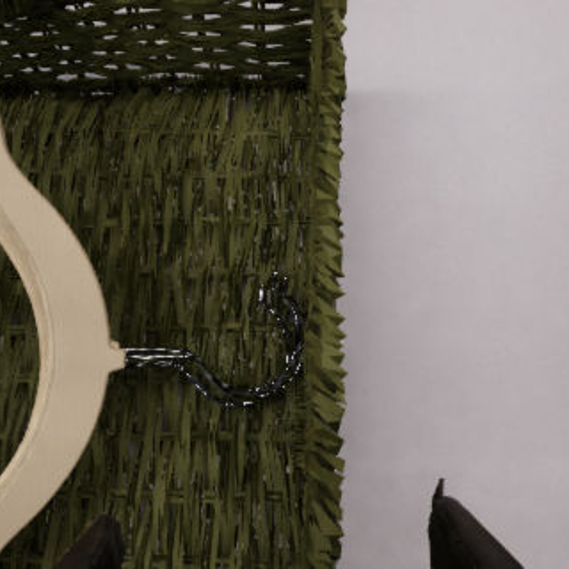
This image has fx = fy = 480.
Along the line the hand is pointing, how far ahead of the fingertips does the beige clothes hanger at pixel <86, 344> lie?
3.1 inches
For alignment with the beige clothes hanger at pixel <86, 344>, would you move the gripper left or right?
left
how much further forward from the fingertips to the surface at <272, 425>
3.7 inches
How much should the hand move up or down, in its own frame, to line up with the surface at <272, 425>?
down: 2.4 inches
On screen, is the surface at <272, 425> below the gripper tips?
no
